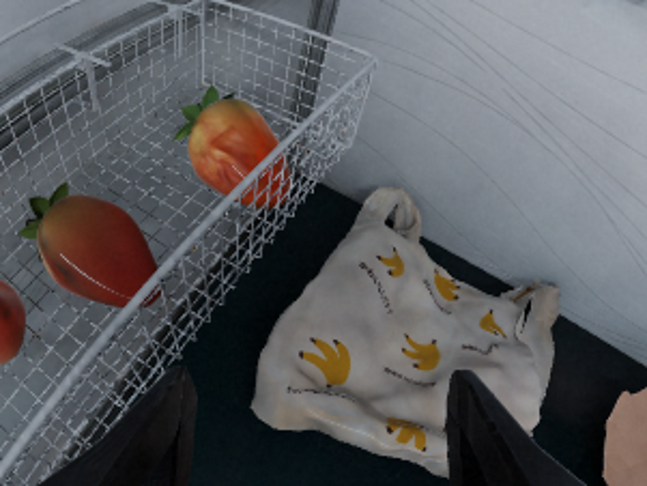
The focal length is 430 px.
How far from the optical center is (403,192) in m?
0.694

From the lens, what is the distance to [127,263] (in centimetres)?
20.0

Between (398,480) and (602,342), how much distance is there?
0.477m

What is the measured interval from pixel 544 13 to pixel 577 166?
21.8 cm

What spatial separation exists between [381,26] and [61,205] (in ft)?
1.559

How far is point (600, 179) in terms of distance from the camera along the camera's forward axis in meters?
0.517

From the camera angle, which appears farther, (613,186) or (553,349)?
(553,349)

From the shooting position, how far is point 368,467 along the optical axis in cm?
48.4

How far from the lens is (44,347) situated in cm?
36.1

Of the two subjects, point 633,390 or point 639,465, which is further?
point 633,390

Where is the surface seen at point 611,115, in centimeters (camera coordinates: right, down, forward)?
(36.6, -16.5, 44.9)

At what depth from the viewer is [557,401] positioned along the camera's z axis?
1.915 ft

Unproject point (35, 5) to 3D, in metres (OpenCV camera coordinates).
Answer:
(-0.173, -0.146, 0.194)

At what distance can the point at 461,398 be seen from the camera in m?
0.091

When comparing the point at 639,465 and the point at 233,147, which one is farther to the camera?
the point at 639,465

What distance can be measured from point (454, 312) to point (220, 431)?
364mm

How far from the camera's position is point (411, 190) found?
27.29 inches
